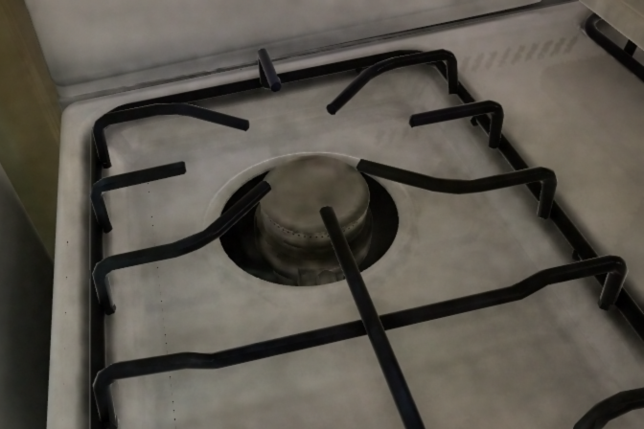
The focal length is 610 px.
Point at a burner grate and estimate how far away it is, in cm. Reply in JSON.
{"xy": [411, 418], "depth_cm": 20.2}
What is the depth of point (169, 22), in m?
0.394
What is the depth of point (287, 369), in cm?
28.2
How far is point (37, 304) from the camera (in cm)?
42.8
